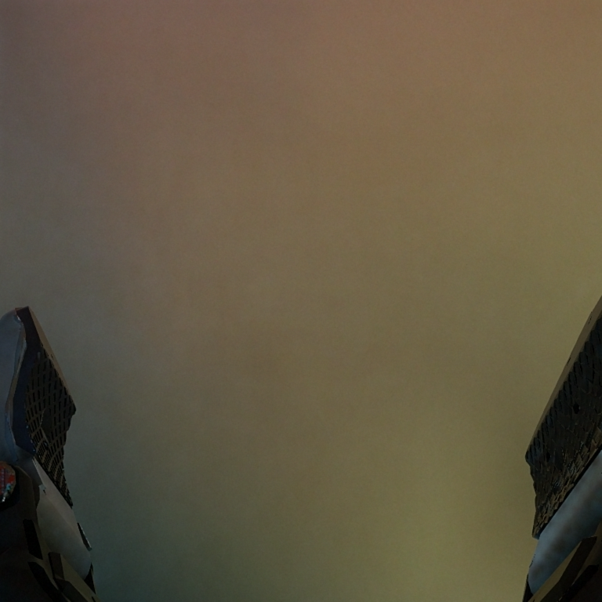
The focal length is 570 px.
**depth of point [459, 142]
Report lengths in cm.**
About 25.7 cm.

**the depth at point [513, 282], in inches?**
About 10.3 in.

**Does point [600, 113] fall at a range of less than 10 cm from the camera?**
No.

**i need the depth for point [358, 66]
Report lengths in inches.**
About 10.1 in.

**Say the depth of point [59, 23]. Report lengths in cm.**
About 25.7 cm.

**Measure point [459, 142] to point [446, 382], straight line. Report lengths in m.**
About 0.110 m.

